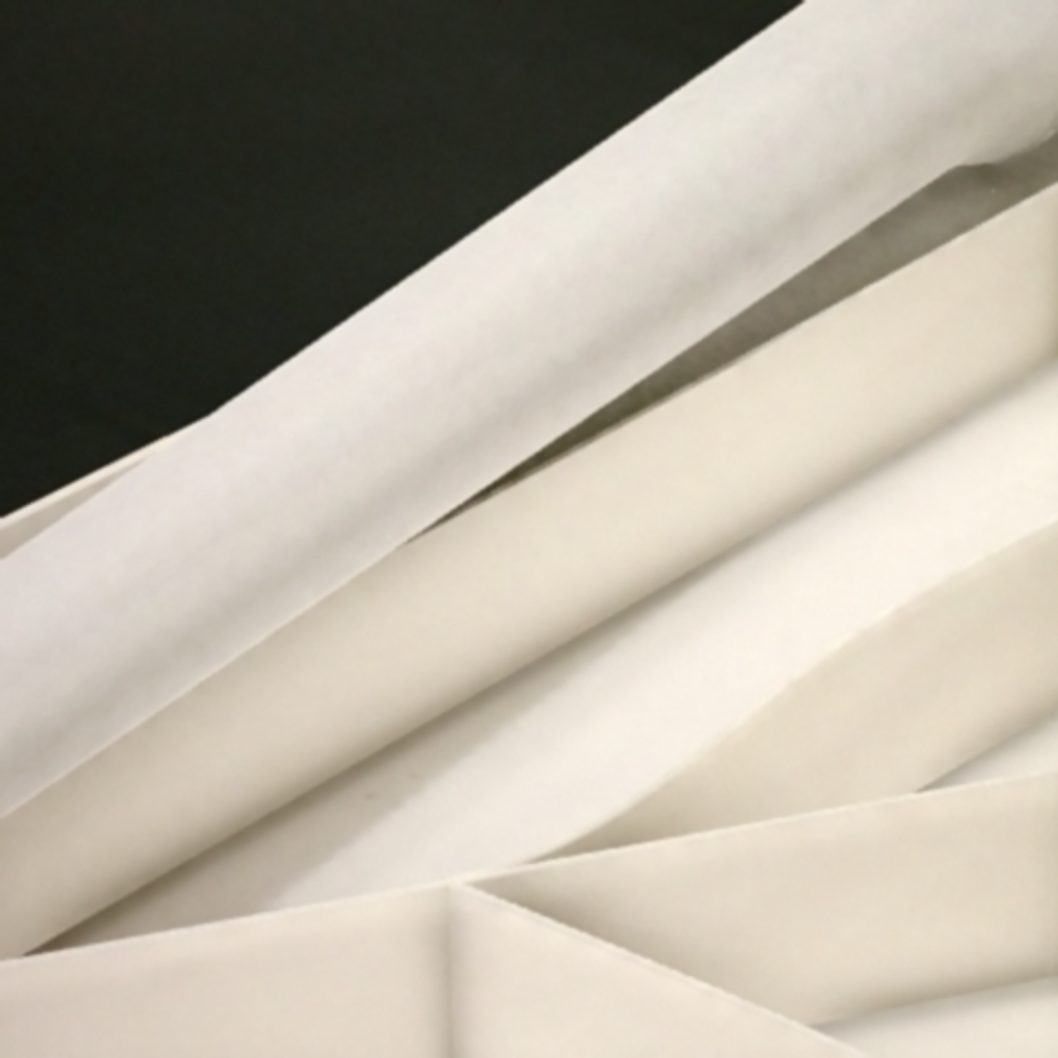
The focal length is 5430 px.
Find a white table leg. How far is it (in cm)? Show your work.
Pixel: (752, 162)
Edge pixels: (469, 234), (587, 416)
Apparent size = √((587 - 469)² + (416 - 234)²) = 217 px
Actual size ≈ 3.6 cm
Distance from the camera = focal length · actual size / apparent size = 5430 · 3.6 / 217 = 90.1 cm
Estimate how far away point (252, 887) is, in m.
0.853
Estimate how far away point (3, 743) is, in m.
0.779
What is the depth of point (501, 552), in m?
0.900
